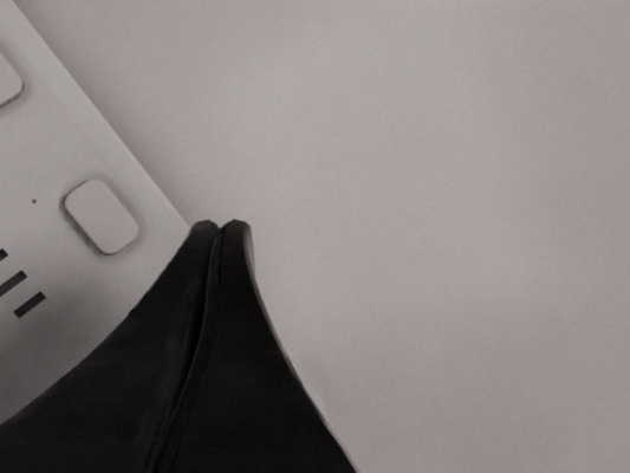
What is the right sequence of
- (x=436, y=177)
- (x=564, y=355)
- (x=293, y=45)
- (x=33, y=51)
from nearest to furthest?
(x=33, y=51) → (x=293, y=45) → (x=436, y=177) → (x=564, y=355)

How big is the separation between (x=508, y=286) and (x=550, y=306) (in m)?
0.025

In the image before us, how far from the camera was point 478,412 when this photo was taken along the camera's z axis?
223 mm

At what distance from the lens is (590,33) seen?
261 mm

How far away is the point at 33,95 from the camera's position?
0.433 feet

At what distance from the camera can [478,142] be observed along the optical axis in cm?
22.8

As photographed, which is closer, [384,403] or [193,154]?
[193,154]

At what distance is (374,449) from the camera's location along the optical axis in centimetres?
20.1

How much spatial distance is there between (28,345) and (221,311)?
0.231 feet

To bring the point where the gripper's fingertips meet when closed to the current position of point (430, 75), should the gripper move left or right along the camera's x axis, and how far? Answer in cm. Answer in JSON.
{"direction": "right", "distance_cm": 6.1}

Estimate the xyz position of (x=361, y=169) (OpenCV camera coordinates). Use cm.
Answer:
(1.6, -2.4, 20.3)

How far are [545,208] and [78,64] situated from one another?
18.8cm

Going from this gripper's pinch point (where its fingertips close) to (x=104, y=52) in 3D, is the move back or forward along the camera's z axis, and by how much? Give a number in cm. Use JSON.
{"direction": "forward", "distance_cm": 5.1}

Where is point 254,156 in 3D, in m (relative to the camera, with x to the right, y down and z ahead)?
(-0.020, -0.026, 0.186)

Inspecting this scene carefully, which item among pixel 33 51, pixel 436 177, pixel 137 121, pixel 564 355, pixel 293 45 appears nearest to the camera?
pixel 33 51

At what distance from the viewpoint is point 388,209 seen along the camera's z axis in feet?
0.682

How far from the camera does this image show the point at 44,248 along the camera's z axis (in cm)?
13.2

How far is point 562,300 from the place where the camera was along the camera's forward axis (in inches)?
9.67

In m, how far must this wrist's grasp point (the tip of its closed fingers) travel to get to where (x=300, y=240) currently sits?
0.078

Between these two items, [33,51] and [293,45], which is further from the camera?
[293,45]

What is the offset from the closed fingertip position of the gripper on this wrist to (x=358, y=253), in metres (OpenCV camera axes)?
(0.032, 0.001, 0.087)

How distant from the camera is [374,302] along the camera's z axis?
0.668 feet

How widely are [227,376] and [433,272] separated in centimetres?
15.5

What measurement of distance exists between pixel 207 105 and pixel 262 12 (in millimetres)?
38

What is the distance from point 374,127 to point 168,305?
0.138 m

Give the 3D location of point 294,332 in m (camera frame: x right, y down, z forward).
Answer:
(-0.007, 0.032, 0.189)

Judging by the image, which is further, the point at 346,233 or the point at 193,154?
the point at 346,233
